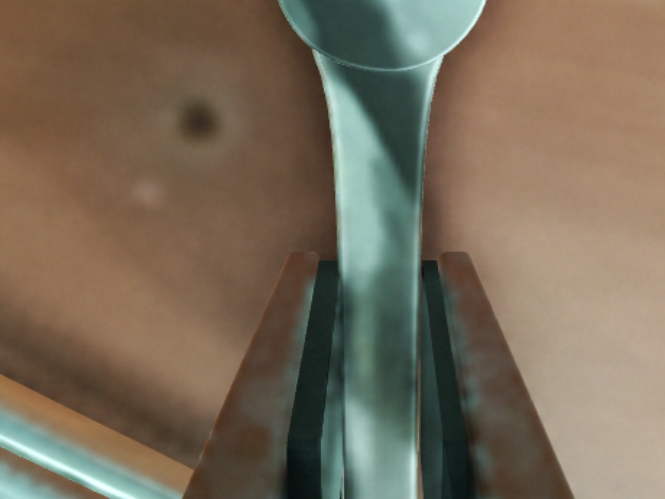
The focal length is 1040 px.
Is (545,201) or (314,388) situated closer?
(314,388)

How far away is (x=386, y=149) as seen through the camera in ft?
0.425

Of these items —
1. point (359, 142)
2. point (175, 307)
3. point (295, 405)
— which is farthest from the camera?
point (175, 307)

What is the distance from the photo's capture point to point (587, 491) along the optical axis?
6.48 inches

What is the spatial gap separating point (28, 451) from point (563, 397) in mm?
77

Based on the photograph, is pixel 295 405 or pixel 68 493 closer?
pixel 295 405

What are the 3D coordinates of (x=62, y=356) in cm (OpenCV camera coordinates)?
(-4.0, 1.6, 15.7)

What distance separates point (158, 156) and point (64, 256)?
21mm

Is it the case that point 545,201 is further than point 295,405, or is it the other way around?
point 545,201

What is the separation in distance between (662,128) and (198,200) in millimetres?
64

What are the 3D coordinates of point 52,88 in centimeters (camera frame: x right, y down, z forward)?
(-3.7, -2.1, 13.8)

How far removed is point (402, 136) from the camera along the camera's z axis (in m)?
0.129

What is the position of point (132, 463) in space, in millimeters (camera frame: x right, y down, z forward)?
(-28, 30, 146)

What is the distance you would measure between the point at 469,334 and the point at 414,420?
3.4 centimetres

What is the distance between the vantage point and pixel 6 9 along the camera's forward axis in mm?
134

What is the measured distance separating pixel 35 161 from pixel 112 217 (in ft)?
0.041

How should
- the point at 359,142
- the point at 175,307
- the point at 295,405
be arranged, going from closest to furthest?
1. the point at 295,405
2. the point at 359,142
3. the point at 175,307

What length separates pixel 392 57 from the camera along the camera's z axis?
12.5 cm

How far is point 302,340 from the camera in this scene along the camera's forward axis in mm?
113

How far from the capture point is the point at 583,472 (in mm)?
163

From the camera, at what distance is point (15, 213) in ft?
0.480

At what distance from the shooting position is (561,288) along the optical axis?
149mm

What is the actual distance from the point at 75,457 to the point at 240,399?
5.3 cm
